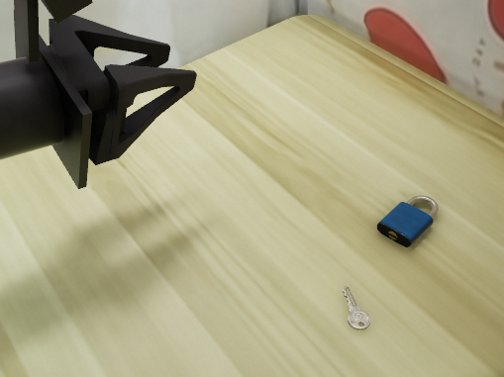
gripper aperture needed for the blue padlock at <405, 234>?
Probably around 0.03m.
